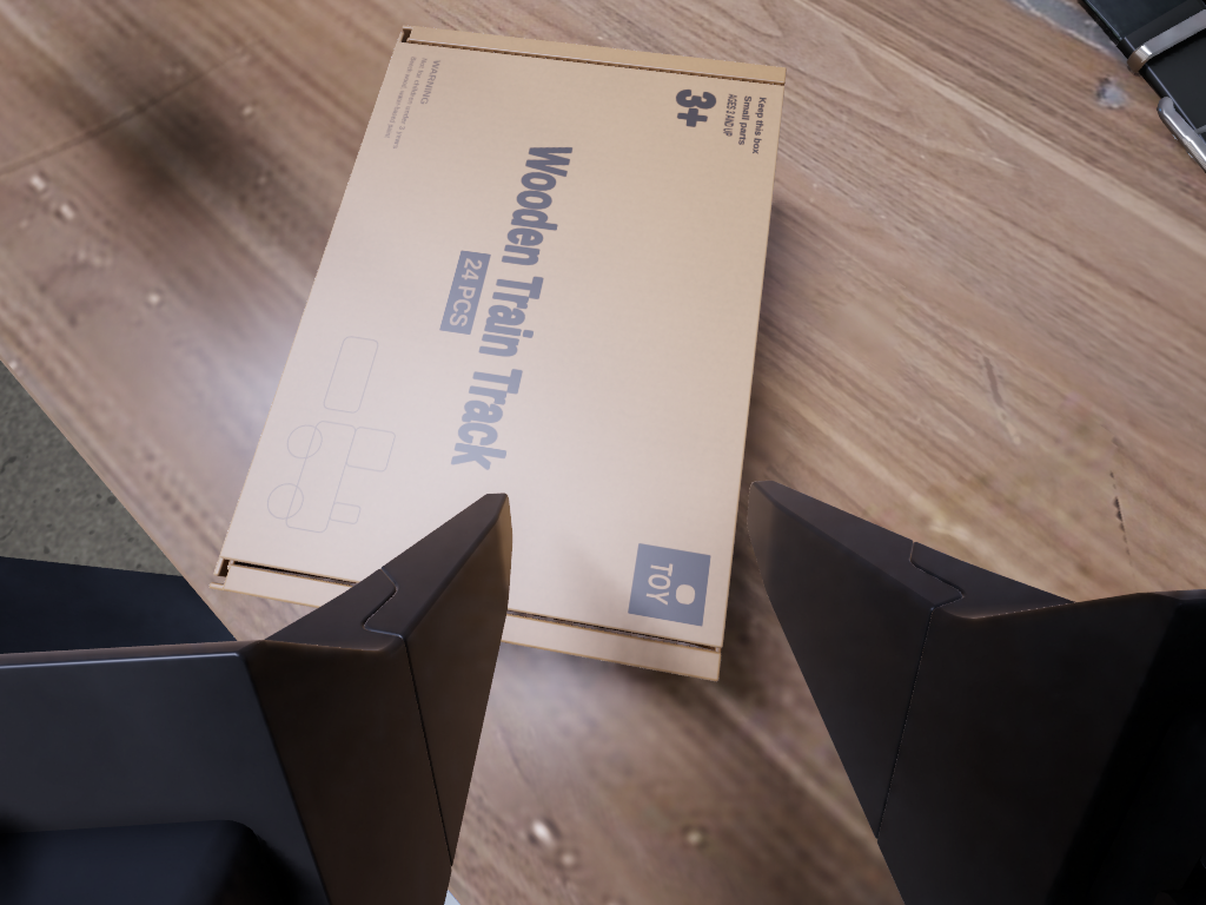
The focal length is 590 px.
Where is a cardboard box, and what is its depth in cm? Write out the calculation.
Pixel: (501, 184)
Opposite edges: (300, 321), (752, 374)
Size in the image = sqrt((752 - 300)^2 + (374 - 321)^2) = 455 px
Real size: about 14.0 cm
Depth = focal length * real size / size in the image = 590 * 14.0 / 455 = 18.2 cm
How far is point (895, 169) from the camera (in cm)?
27.2
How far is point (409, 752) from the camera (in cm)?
6.2
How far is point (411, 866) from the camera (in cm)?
6.3
